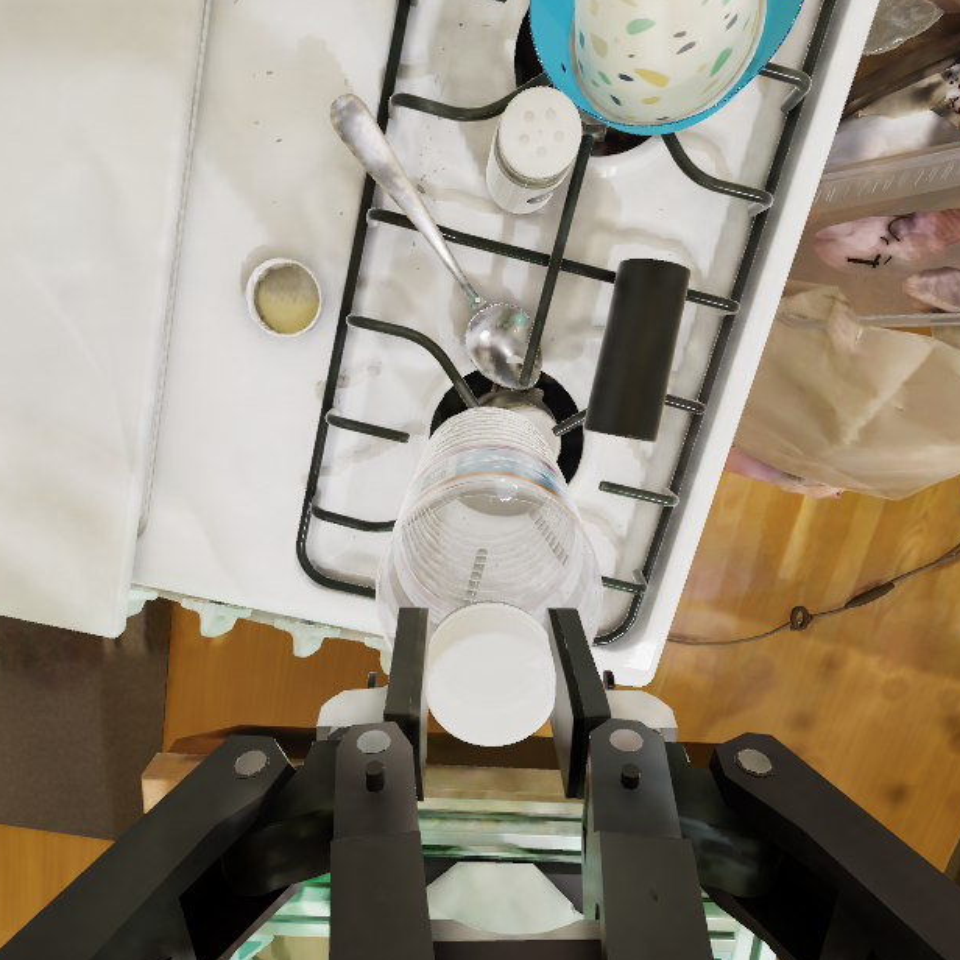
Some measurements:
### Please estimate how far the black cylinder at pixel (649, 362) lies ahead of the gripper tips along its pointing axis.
20.7cm

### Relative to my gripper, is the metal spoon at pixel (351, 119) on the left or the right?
Left

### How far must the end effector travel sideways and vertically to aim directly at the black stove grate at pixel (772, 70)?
15.5cm right, then 15.7cm up

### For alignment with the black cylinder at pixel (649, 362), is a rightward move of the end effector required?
Yes

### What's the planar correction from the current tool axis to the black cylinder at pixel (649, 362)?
9.1cm right, then 2.0cm up

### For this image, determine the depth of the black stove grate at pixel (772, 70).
33.7cm

